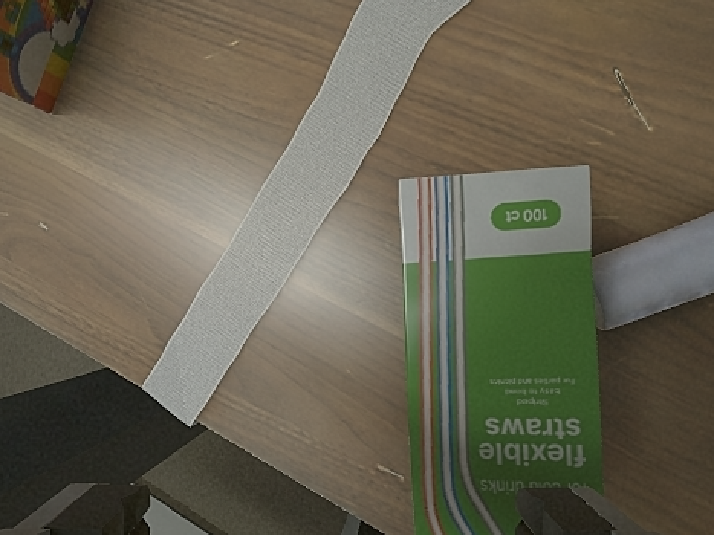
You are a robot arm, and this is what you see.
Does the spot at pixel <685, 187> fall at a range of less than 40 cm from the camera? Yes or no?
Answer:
yes
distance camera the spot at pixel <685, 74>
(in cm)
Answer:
21.1 cm
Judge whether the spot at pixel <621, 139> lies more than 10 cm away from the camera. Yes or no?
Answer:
yes
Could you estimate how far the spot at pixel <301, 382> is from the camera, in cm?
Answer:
23.7 cm
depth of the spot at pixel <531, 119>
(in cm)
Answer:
22.1 cm
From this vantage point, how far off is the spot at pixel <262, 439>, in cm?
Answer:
24.0 cm
